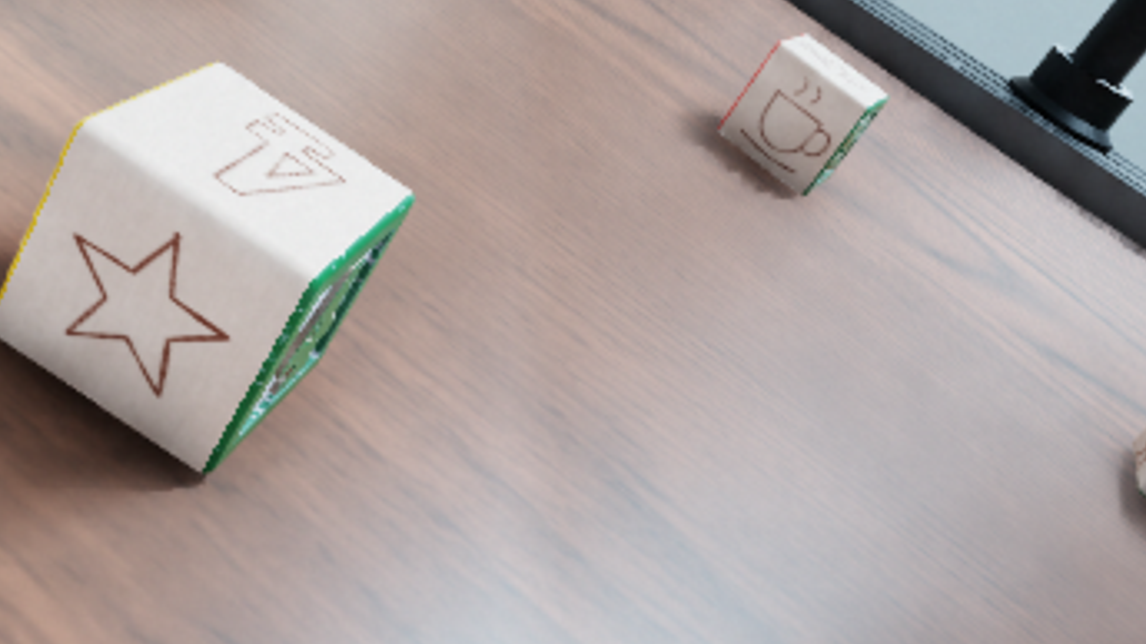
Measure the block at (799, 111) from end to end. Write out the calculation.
True span ≈ 3.2 cm
Edges: (752, 76), (850, 149)
Span in pixels = √((850 − 752)² + (149 − 76)²) = 122 px
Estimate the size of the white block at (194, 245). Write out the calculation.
True span ≈ 4.1 cm
Edges: (93, 399), (288, 106)
Span in pixels = √((288 − 93)² + (399 − 106)²) = 352 px
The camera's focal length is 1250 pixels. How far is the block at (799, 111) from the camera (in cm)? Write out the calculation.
Distance = focal length × true span / span in pixels = 1250 × 3.2 / 122 = 32.8 cm
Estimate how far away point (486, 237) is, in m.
0.224
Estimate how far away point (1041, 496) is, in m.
0.266
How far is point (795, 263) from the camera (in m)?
0.297
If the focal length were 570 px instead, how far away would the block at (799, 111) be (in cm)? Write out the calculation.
Distance = focal length × true span / span in pixels = 570 × 3.2 / 122 = 15.0 cm
